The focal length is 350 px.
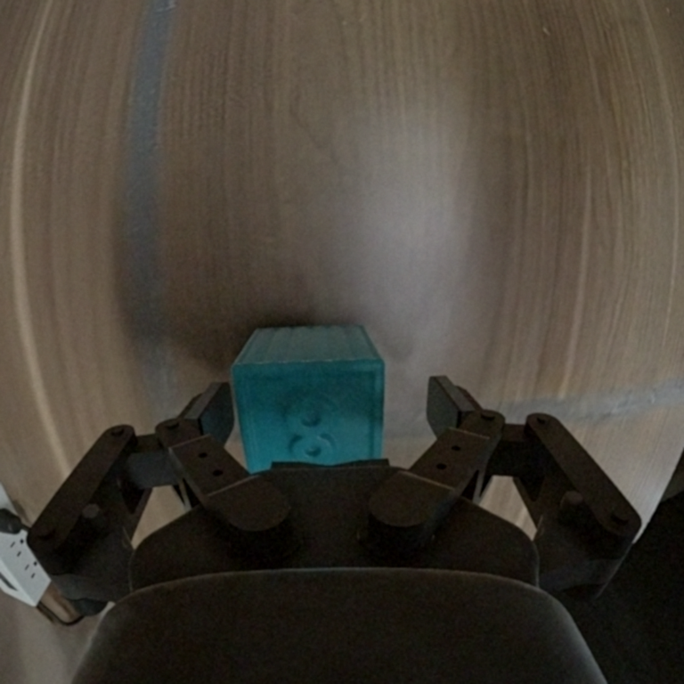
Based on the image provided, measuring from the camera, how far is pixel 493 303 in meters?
0.17

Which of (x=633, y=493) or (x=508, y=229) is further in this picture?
(x=633, y=493)

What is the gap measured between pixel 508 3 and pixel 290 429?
10.37 inches

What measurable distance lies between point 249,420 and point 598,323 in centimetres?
21.0

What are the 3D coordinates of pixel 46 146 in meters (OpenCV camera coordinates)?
(-0.172, -0.114, 0.130)

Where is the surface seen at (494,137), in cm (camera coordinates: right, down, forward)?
(8.0, -10.7, 15.0)

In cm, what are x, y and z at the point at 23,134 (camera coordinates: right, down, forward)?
(-19.5, -12.8, 12.4)

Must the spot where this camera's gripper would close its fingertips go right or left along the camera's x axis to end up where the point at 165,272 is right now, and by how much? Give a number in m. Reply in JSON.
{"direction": "left", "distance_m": 0.083}

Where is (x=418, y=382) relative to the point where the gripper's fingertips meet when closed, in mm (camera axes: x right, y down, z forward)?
(46, -2, 30)

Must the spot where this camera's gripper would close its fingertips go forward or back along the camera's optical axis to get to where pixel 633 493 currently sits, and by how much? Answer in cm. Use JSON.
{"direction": "forward", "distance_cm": 8.5}

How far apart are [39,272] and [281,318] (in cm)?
15.3

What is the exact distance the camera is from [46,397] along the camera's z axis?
17.2 cm

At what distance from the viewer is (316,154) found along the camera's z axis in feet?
0.49

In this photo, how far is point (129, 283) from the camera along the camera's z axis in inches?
6.24

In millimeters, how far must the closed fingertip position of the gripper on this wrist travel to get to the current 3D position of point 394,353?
44

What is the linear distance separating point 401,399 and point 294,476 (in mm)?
114

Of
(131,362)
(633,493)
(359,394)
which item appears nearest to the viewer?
(359,394)

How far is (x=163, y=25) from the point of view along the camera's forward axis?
118 mm

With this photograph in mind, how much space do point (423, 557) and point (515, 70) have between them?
0.734 feet

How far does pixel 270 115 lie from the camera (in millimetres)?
141

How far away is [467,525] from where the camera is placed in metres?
0.06

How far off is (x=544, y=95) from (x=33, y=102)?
30.6 centimetres

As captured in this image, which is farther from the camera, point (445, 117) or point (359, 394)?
point (445, 117)

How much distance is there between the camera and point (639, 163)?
0.506ft

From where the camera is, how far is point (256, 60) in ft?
0.43

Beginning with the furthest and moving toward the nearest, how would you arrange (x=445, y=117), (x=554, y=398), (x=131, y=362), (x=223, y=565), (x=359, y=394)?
(x=554, y=398)
(x=131, y=362)
(x=445, y=117)
(x=359, y=394)
(x=223, y=565)
